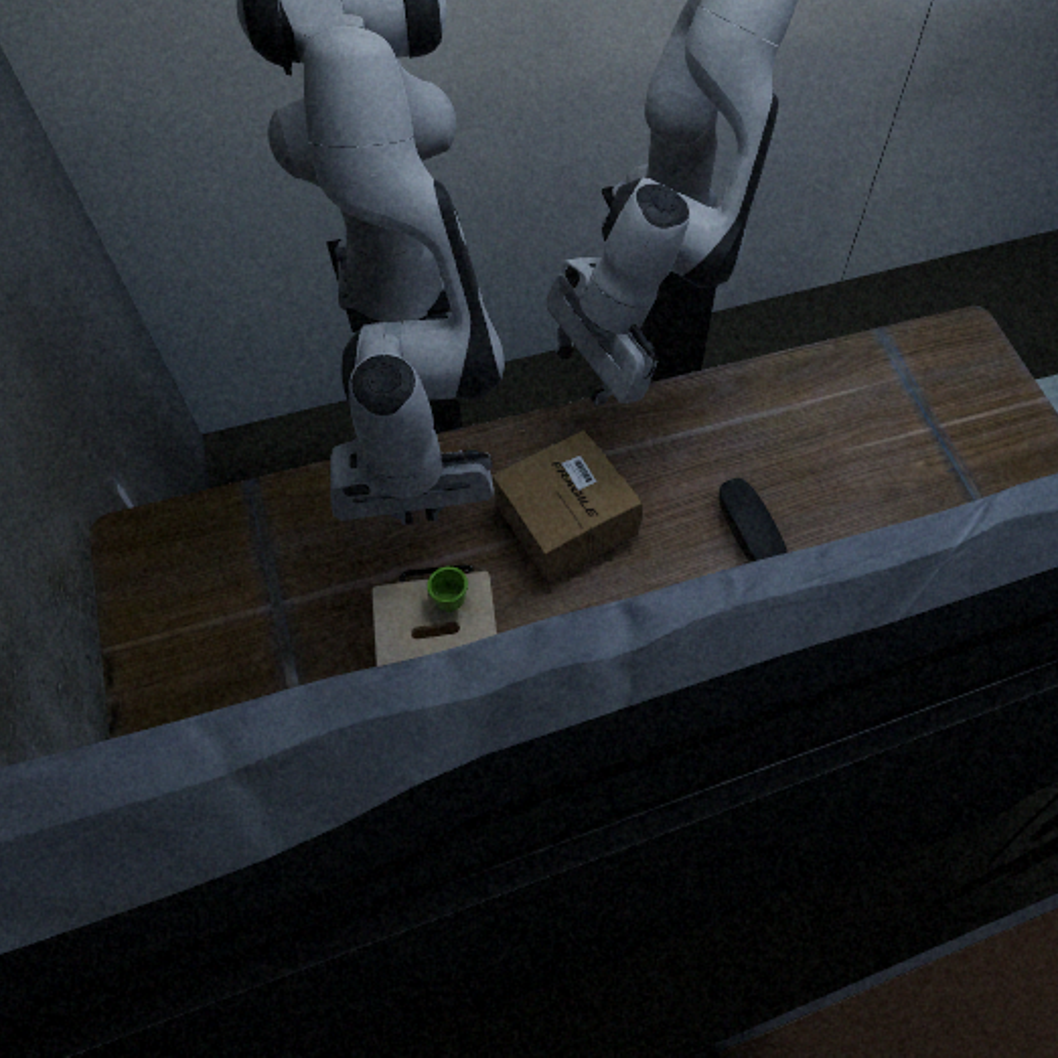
Operator: Distance of the cardboard box at (546, 493) from the lens, in m? No need to be exact. Return JSON.
Robot: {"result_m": 1.5}
Operator: How far is the dark grey glasses case from me, looking through this camera, in m? No need to be exact. Return JSON.
Robot: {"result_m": 1.5}
